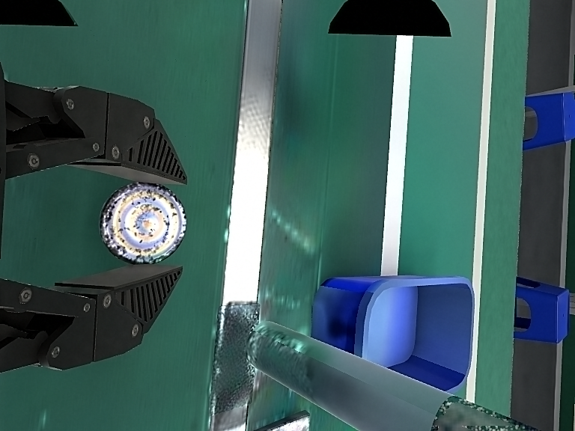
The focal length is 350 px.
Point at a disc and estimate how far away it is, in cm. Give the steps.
Pixel: (130, 227)
Endpoints: (98, 223), (186, 223)
Apparent size = 186 − 98 = 88 px
True size ≈ 4.7 cm
Depth = focal length × true size / apparent size = 350 × 4.7 / 88 = 18.7 cm
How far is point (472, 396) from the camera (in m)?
0.63
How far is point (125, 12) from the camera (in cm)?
25.2
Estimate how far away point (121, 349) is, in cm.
14.3
